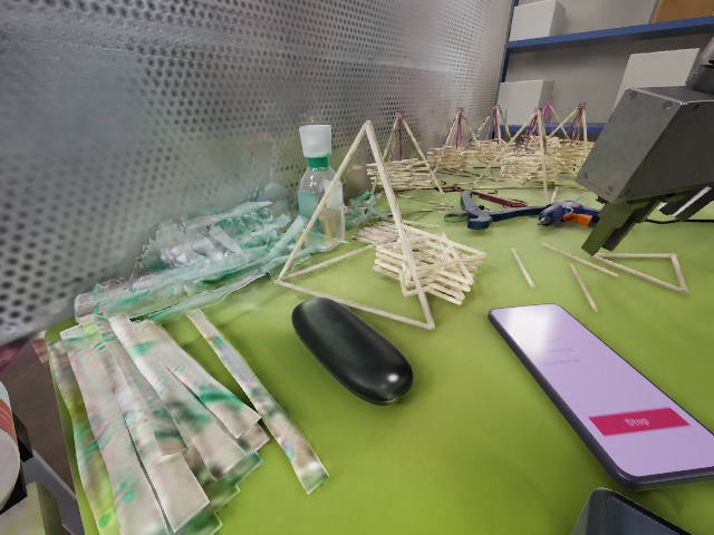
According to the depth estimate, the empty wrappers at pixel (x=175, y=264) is 34.9 centimetres from the camera.
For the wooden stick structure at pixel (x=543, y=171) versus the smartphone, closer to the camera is the smartphone.
